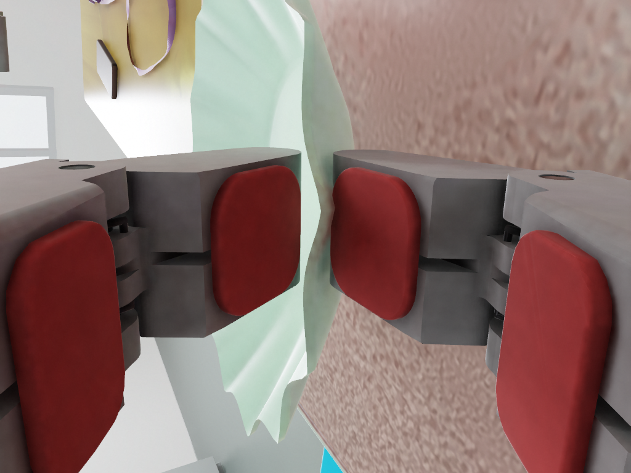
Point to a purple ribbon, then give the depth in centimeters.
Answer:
(170, 23), 60.5 centimeters

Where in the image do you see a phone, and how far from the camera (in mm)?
[107,63], 925 mm

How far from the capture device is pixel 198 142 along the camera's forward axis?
0.922 feet

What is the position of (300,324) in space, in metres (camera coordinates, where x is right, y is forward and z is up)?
(-0.006, 0.215, -0.036)

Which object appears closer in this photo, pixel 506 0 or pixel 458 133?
pixel 506 0

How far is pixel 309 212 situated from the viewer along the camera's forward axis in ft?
0.692

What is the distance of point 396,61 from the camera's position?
250 mm

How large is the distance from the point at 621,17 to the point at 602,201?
12.2 centimetres

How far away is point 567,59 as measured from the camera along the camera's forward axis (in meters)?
0.176

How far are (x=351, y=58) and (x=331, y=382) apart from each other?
7.73 inches

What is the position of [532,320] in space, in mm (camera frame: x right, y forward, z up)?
(28, 67, -11)

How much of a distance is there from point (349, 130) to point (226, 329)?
13.5cm

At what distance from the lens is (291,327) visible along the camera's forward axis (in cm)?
22.0

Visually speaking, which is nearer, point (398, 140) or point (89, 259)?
point (89, 259)

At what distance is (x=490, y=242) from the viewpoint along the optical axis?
0.322 feet

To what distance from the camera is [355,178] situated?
0.377 feet

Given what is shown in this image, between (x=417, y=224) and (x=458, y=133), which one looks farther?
(x=458, y=133)

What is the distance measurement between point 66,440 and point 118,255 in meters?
0.036

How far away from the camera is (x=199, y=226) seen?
0.327 feet
